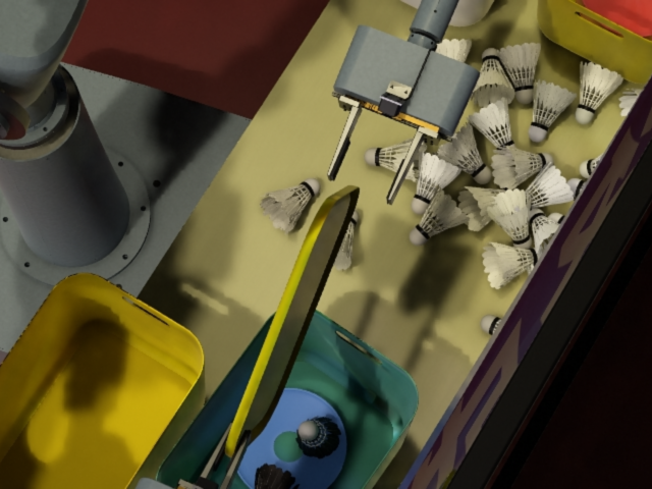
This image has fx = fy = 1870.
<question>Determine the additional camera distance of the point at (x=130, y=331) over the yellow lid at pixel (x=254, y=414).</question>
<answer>Around 0.39 meters</answer>
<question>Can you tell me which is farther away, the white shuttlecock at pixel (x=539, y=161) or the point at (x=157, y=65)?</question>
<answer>The point at (x=157, y=65)</answer>
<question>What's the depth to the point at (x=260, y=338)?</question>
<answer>Around 2.44 meters</answer>
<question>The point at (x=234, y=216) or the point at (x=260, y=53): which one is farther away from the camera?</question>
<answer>The point at (x=260, y=53)</answer>
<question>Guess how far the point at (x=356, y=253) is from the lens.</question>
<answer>Around 2.65 meters</answer>
